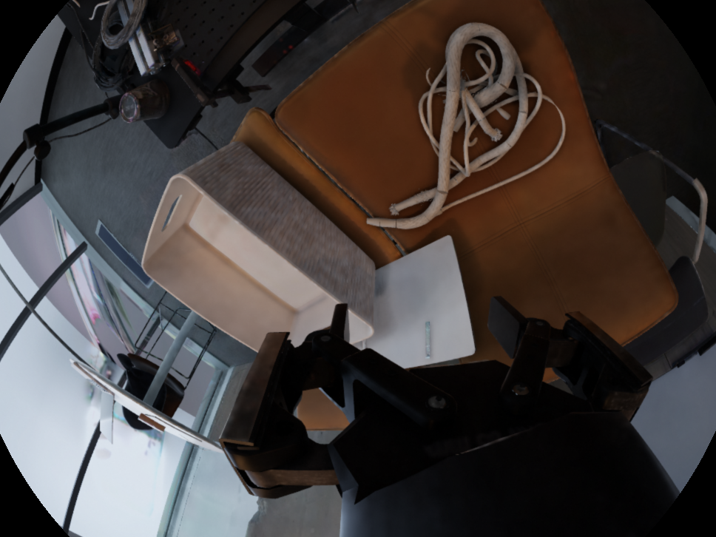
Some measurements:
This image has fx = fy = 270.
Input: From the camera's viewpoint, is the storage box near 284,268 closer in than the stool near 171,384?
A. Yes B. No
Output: A. Yes
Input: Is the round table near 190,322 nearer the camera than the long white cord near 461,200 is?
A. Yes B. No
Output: B. No
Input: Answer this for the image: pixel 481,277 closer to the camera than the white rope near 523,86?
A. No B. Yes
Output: A. No
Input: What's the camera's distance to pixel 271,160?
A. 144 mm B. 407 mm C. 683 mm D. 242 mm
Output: B. 407 mm
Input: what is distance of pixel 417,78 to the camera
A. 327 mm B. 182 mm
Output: A. 327 mm
